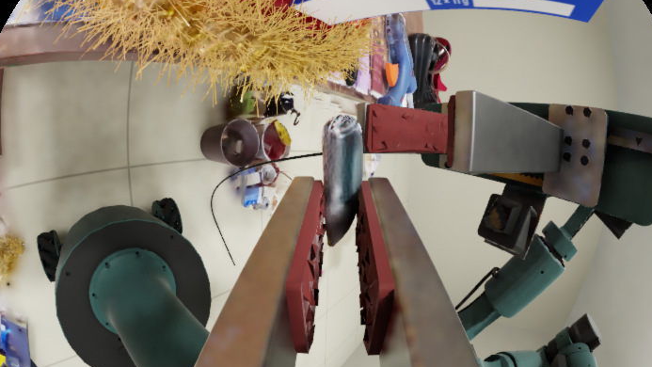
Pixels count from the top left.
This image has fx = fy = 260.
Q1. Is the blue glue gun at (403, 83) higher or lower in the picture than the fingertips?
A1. Higher.

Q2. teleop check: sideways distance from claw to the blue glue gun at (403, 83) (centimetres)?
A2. Right: 11.2 cm.

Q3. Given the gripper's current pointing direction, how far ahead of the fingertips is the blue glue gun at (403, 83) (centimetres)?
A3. 41.1 cm.

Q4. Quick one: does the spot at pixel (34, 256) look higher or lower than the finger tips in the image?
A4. Lower.

